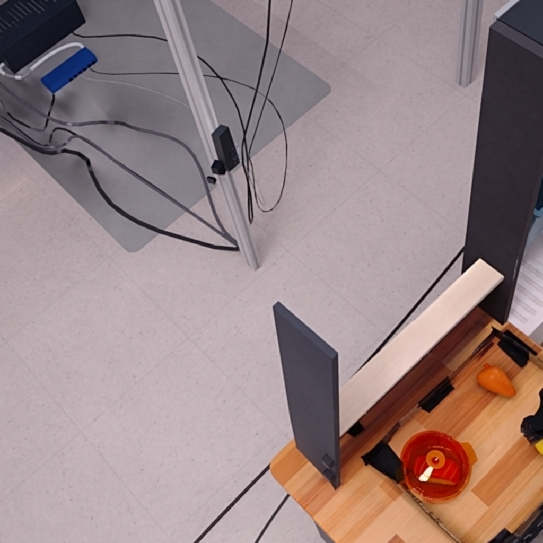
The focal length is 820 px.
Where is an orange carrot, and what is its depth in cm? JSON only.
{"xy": [490, 374], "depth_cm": 110.2}
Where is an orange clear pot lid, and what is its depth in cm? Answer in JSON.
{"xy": [425, 465], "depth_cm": 103.5}
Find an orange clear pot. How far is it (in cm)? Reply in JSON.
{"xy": [472, 458], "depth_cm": 104.6}
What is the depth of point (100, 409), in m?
1.78
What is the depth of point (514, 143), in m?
0.85
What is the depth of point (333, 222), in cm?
192.3
